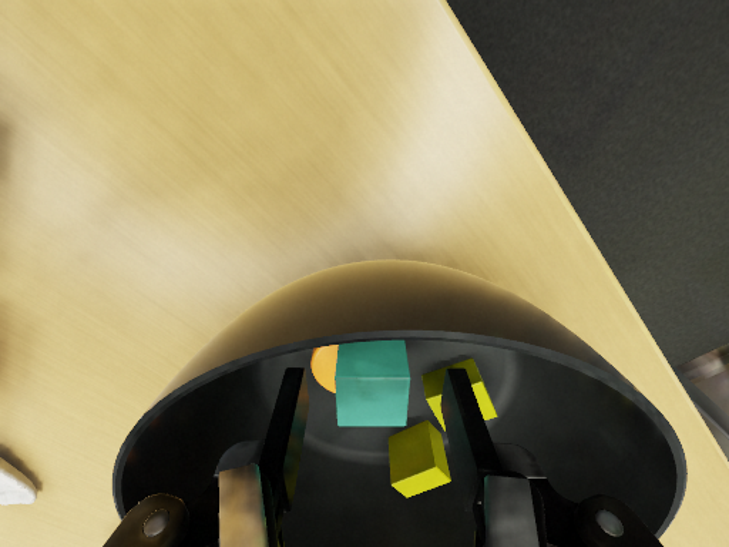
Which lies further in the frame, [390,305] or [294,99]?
[294,99]

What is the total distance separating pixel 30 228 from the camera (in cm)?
13.0

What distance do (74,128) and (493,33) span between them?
3.646 ft

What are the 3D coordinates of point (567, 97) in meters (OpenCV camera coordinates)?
(0.609, -0.528, 0.991)

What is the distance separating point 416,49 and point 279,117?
0.157ft

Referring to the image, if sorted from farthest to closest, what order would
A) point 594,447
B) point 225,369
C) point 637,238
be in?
point 637,238 > point 594,447 > point 225,369

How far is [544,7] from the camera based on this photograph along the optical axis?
888 millimetres

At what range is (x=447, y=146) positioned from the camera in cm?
11.4

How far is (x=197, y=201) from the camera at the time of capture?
12.4cm

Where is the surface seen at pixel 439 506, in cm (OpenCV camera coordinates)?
(4.0, 12.4, 17.6)

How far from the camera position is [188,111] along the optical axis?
0.359ft

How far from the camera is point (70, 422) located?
0.189 meters

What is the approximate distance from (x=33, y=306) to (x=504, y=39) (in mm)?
1157

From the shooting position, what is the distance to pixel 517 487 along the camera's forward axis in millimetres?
73

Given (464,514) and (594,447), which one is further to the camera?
(464,514)

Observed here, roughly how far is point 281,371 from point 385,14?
0.147m

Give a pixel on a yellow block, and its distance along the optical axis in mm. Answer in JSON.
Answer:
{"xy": [415, 443], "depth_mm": 171}

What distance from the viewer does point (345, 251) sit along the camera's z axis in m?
0.134
